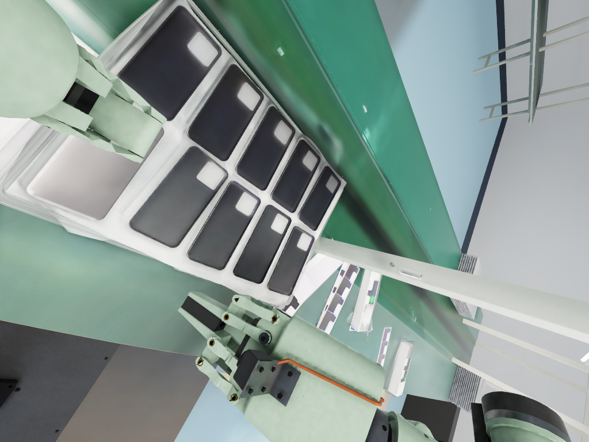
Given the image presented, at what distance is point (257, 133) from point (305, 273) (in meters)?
0.41

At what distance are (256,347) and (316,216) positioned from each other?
0.40 m

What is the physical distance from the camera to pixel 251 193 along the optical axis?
436mm

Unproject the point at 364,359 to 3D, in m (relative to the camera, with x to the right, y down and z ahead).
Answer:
(0.063, 0.124, 0.186)

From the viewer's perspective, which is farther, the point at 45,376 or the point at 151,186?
the point at 45,376

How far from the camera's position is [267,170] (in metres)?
0.46

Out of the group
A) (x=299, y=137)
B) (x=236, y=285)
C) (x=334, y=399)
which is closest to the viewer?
(x=334, y=399)

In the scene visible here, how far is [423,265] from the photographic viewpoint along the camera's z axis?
418 mm

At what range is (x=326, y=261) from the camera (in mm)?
694

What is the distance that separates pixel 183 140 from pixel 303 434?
0.41 meters

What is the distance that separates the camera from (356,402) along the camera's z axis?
0.17 m

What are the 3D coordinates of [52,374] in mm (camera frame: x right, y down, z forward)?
(-745, 472, 638)

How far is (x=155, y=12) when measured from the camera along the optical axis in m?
0.31

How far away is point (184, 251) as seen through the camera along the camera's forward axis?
37.4cm

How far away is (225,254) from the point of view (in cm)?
42.0

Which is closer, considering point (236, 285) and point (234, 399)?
point (234, 399)

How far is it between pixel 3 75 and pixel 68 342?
3.176ft
